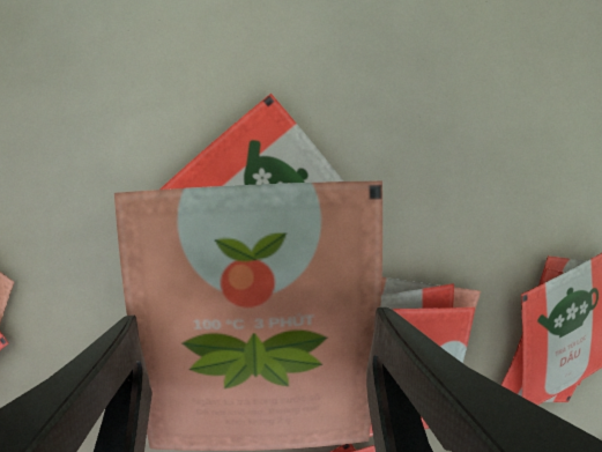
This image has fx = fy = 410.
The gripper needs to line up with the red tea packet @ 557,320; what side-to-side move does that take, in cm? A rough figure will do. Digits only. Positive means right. 15
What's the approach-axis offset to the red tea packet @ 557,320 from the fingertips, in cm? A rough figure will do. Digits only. 4
